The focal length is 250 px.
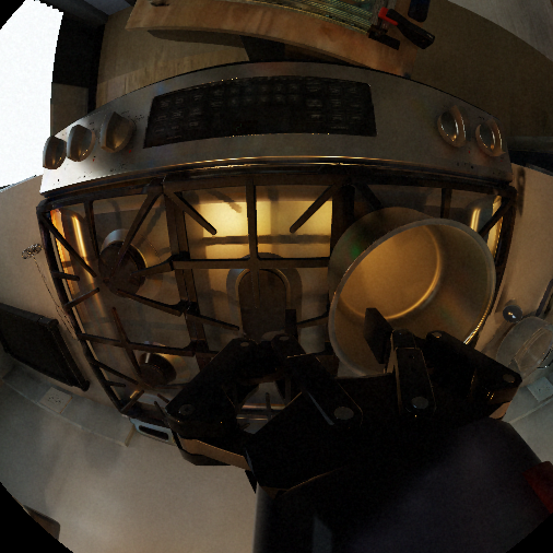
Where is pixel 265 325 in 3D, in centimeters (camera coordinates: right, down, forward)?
(-1.8, 7.7, 39.6)

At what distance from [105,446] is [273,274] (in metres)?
0.66

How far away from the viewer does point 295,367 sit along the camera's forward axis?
0.09 m

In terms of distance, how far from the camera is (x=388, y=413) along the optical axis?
0.07m

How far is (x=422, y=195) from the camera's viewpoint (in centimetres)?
31.2

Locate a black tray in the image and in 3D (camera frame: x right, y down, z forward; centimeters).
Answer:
(34, 340), at (-66.2, 19.2, 45.4)

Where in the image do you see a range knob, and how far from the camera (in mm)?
(79, 151), 250 mm

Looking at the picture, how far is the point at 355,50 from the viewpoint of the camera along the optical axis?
31.5 centimetres

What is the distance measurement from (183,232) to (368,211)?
0.26 meters

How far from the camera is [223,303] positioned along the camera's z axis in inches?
16.23

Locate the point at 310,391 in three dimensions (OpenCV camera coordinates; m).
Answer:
(0.011, 0.038, 0.076)

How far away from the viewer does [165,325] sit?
17.42 inches

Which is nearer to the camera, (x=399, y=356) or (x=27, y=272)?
(x=399, y=356)

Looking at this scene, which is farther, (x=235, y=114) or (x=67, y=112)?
(x=67, y=112)

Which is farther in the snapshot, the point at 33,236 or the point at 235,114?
the point at 33,236

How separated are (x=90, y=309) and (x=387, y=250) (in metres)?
0.54

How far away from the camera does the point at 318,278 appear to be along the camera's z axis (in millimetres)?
384

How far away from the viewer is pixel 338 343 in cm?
21.2

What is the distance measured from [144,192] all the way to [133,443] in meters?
0.63
